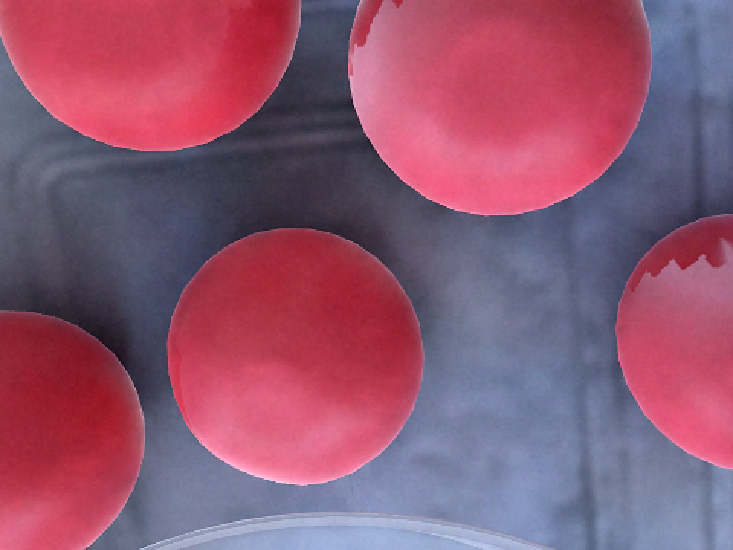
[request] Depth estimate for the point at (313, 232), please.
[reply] approx. 23.1 centimetres
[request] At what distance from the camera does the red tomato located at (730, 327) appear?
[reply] approx. 20.4 centimetres
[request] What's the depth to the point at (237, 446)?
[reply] approx. 22.1 centimetres
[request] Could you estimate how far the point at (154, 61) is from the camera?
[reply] approx. 18.6 centimetres
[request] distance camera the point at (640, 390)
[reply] approx. 22.3 centimetres
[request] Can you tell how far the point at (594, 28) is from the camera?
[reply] approx. 18.3 centimetres
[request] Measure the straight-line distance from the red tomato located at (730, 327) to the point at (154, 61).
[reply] approx. 12.1 centimetres
